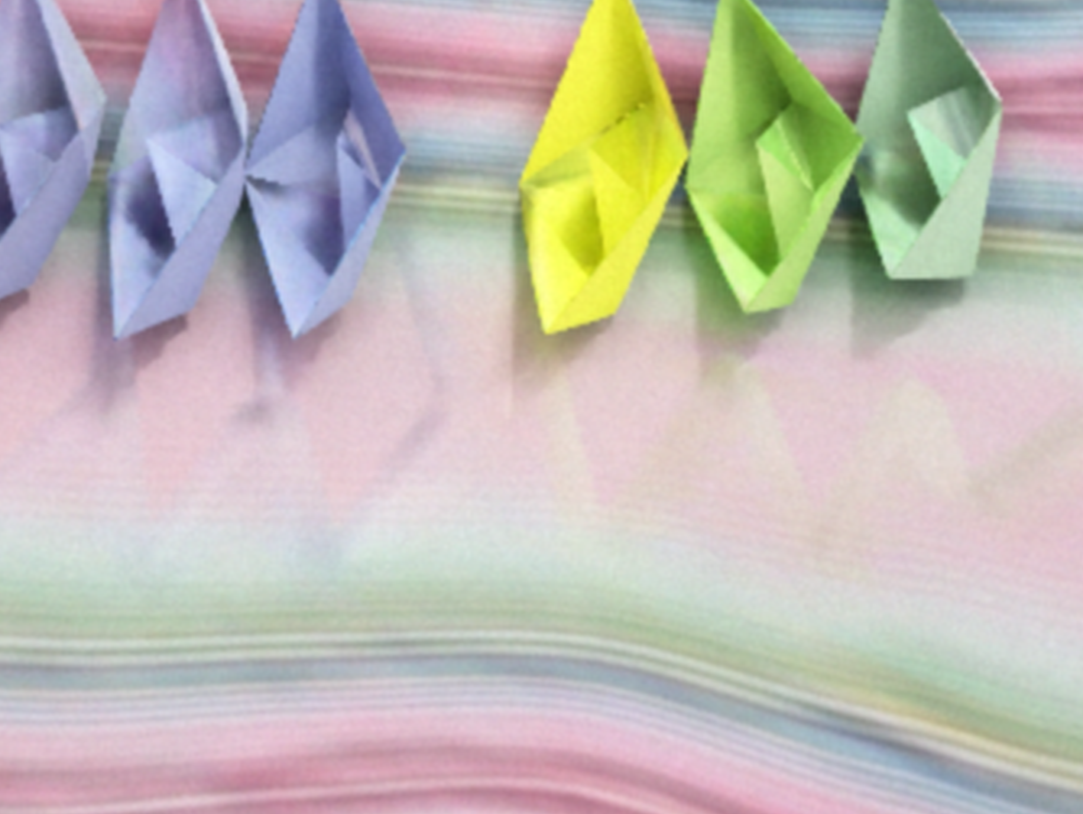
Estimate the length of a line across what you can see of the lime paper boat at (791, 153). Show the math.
Actual size ≈ 3.4 cm
Opposite edges: (693, 134), (852, 165)
Size in the image = sqrt((852 - 693)^2 + (165 - 134)^2) = 162 px
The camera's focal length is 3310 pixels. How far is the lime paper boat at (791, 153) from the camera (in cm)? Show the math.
Distance from the camera = focal length * actual size / size in the image = 3310 * 3.4 / 162 = 69.5 cm
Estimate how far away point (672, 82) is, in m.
0.688
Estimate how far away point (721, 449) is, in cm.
64.1
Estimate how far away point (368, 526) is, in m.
0.630
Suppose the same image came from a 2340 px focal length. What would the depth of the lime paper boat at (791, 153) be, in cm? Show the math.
Distance from the camera = focal length * actual size / size in the image = 2340 * 3.4 / 162 = 49.1 cm
